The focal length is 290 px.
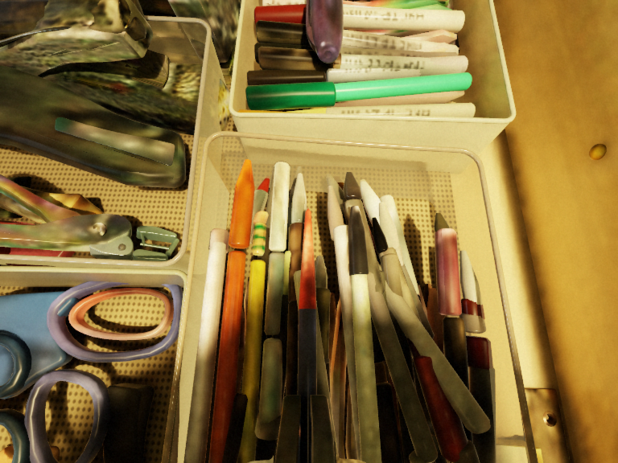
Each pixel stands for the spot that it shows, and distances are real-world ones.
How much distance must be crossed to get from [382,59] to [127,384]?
9.14 inches

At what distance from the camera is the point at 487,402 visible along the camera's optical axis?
0.426ft

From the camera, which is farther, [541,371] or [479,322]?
[541,371]

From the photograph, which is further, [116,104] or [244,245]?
[116,104]

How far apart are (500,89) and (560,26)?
0.052 meters

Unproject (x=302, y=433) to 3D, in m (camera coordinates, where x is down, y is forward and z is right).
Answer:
(0.077, 0.111, -0.003)

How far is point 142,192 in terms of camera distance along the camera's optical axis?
0.190 metres

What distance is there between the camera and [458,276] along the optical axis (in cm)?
14.0

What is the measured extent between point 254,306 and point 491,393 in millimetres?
114

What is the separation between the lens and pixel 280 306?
0.454 feet

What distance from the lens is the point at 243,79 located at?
7.08 inches

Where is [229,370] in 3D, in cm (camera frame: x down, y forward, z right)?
(6.1, 12.7, -3.5)

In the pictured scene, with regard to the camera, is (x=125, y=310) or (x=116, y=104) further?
(x=116, y=104)

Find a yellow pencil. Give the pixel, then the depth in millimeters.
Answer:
[247, 435], 121 millimeters

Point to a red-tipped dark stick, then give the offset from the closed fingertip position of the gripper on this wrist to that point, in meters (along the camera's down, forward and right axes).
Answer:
(309,288), offset (-0.049, 0.011, 0.001)

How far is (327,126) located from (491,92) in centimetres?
10.1

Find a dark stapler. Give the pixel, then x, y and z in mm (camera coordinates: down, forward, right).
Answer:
(35, 117), at (-62, 158, -150)

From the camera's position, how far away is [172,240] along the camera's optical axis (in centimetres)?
17.1

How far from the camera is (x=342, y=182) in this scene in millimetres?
180

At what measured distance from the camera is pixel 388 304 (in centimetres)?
13.7
